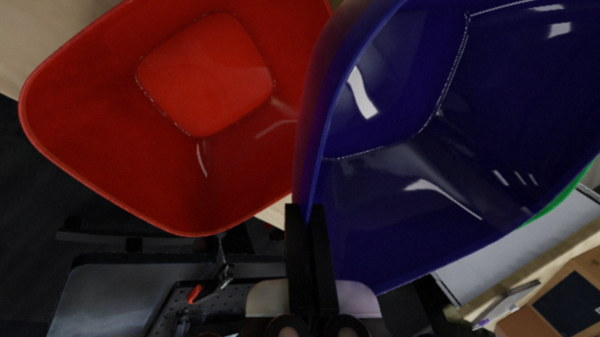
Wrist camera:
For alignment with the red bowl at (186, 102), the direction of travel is left.
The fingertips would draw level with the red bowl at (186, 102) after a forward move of 16 cm.
